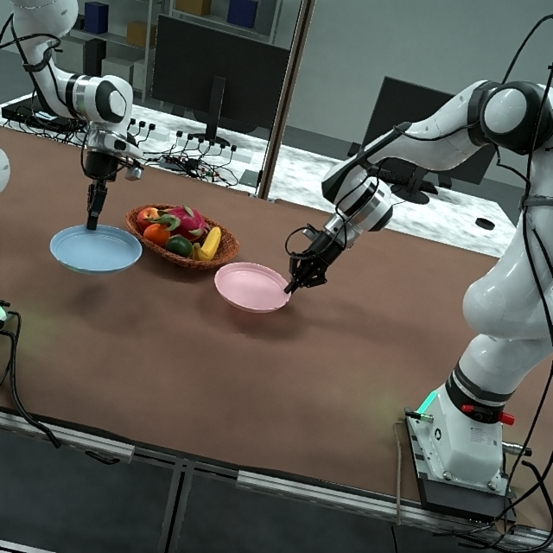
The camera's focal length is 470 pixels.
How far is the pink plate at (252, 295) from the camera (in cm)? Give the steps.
Physical span ~ 19.7 cm
Edges: (215, 277), (289, 298)
Span in the image = sqrt((289 - 215)**2 + (298 - 277)**2) = 77 px
Distance from the camera = focal length * physical span / span in the image = 470 * 19.7 / 77 = 120.2 cm
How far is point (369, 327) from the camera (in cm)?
129.3
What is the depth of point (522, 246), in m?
0.780
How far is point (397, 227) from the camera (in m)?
1.925
